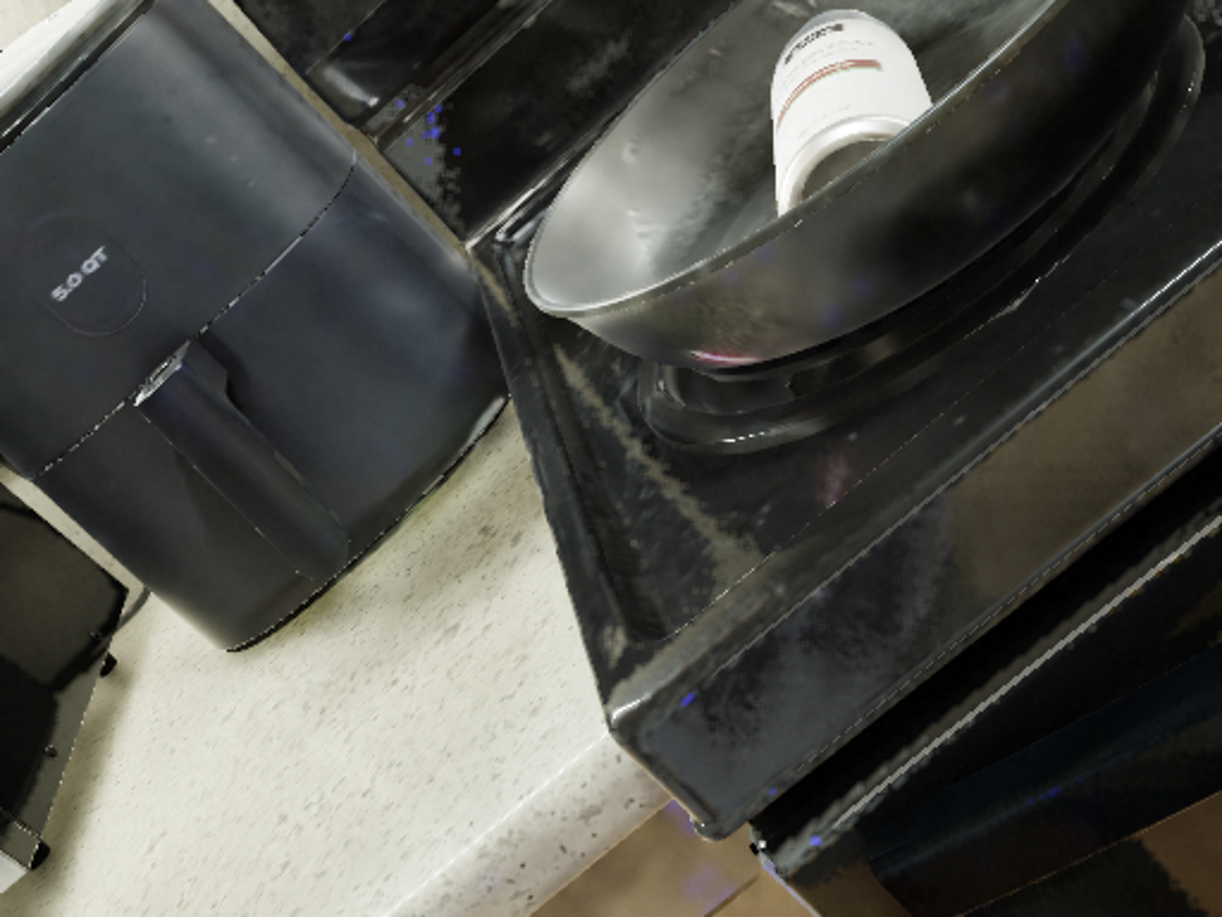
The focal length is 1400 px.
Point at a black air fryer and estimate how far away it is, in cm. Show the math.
Location: (287, 423)
Edge pixels: (134, 576), (455, 262)
Size in pixels = √((455 - 134)² + (576 - 262)²) = 449 px
Physical size ≈ 25.5 cm
Depth = focal length × physical size / size in pixels = 1400 × 25.5 / 449 = 79.5 cm
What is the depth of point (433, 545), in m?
0.741
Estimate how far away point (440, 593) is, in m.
0.687
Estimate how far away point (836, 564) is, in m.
0.360
